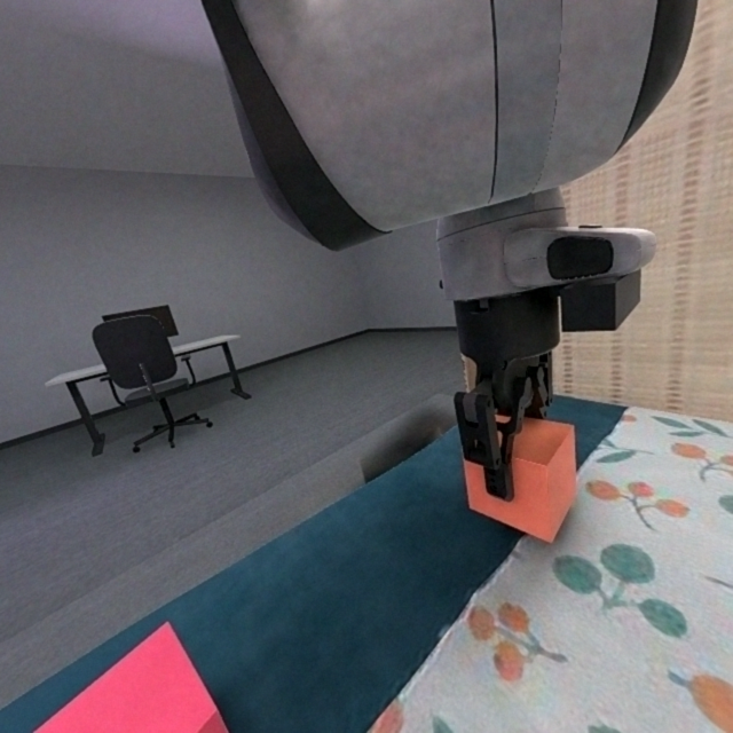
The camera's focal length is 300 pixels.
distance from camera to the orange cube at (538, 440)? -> About 25.5 cm.
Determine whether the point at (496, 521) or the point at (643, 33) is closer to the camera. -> The closer one is the point at (643, 33).
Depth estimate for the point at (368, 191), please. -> That's 13.4 cm.
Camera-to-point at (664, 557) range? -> Its depth is about 23.1 cm.
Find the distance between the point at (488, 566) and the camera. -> Roughly 25.2 cm from the viewpoint.
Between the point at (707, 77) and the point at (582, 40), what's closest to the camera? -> Closer: the point at (582, 40)
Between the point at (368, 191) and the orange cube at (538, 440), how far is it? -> They're about 23.3 cm apart.
